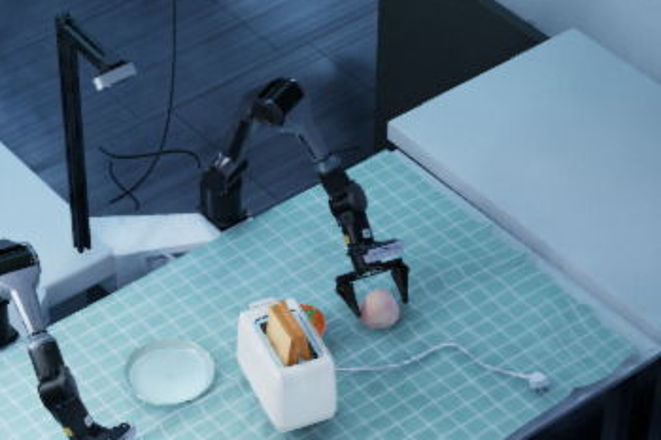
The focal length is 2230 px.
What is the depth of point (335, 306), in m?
4.547
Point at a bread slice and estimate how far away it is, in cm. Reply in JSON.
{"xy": [289, 348], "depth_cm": 419.0}
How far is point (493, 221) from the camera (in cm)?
475.2
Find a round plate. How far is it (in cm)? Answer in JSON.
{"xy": [184, 361], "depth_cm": 443.8}
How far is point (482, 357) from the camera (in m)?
4.430
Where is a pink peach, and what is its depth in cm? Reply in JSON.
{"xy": [376, 304], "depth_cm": 446.4}
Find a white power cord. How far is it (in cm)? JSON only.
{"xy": [535, 378], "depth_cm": 433.5}
